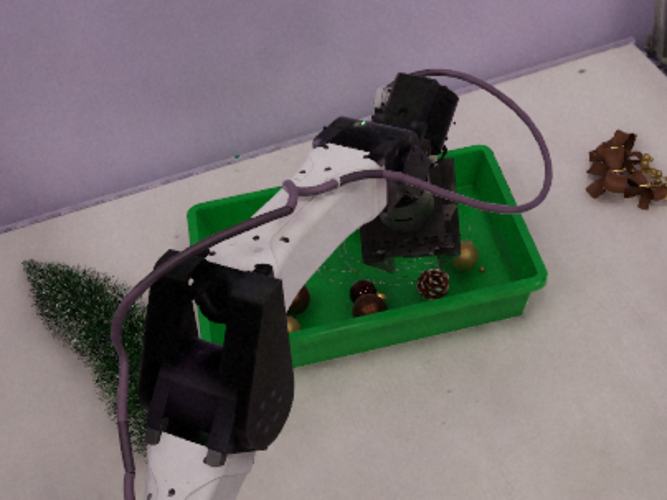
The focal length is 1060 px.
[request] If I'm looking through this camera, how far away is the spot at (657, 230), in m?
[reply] ~1.22 m
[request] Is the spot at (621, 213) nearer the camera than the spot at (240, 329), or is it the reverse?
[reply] the spot at (240, 329)
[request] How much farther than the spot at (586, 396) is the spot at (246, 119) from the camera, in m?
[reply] ~0.34 m
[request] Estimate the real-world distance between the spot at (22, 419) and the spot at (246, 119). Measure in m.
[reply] ~0.49 m
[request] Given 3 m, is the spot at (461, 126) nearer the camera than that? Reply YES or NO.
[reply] YES
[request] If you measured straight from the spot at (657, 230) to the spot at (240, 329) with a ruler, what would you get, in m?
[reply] ~0.68 m
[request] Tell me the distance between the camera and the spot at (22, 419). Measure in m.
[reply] ~1.15 m
